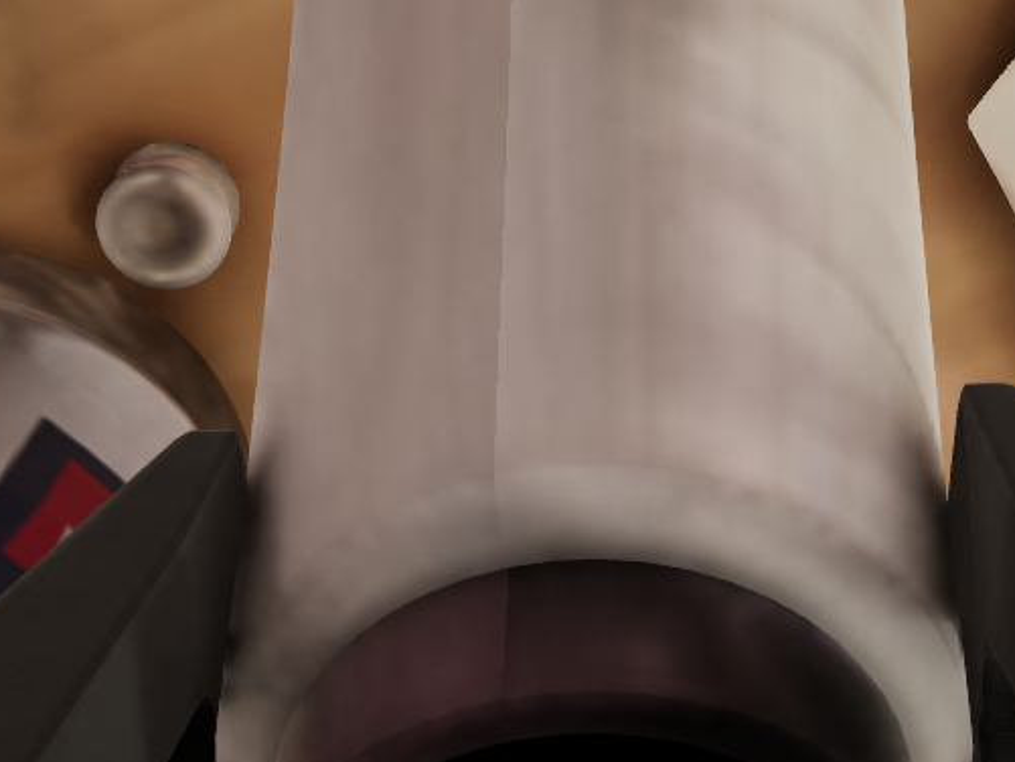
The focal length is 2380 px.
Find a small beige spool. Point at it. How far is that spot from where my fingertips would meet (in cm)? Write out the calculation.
Where the fingertips would meet: at (599, 498), depth ~ 13.0 cm
Small beige spool: at (175, 234), depth ~ 32.2 cm
Forward = object depth - fingertip depth = 32.2 - 13.0 = 19.2 cm
Right of the fingertips ~ -5.9 cm
Down from the fingertips ~ -2.7 cm
Total distance = sqrt(forward**2 + right**2 + down**2) = sqrt(19.2**2 + (-5.9)**2 + (-2.7)**2) = 20.3 cm
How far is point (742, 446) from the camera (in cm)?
11.1
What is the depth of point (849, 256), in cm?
13.2
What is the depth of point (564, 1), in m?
0.14
